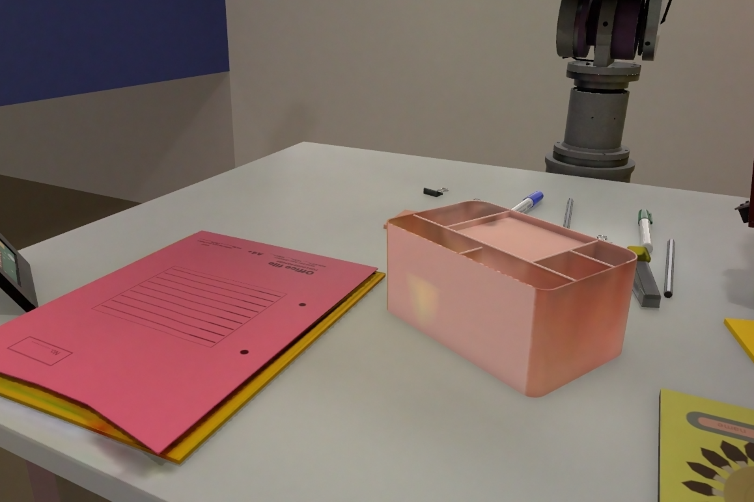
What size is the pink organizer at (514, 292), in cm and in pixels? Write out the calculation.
Actual size ≈ 22.3 cm
Edges: (386, 258), (624, 338)
Size in pixels = sqrt((624 - 386)^2 + (338 - 258)^2) = 251 px
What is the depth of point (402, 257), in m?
0.59
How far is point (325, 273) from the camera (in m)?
0.69
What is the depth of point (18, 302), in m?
0.61
